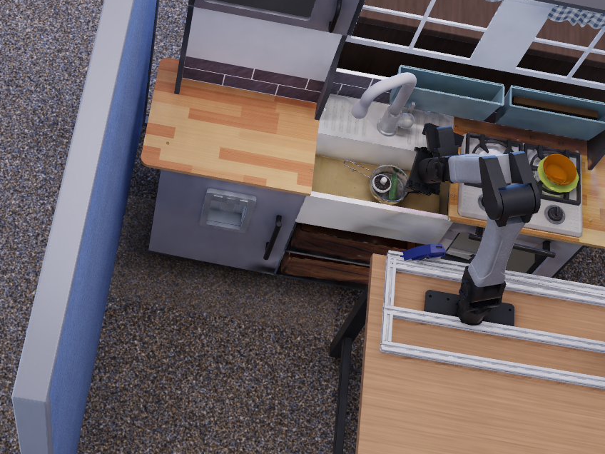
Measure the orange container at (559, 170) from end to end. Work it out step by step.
Physical size ~ 7.4 cm
Endpoints: (543, 169), (576, 169)
Size in the image = 576 - 543 = 33 px
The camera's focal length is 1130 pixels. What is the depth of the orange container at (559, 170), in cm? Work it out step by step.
Distance = focal length * physical size / size in the image = 1130 * 7.4 / 33 = 253.4 cm
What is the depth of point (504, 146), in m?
2.655
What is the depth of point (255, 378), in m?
2.893
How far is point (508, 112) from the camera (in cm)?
257.7
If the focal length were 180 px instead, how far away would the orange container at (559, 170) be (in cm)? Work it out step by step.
Distance = focal length * physical size / size in the image = 180 * 7.4 / 33 = 40.4 cm
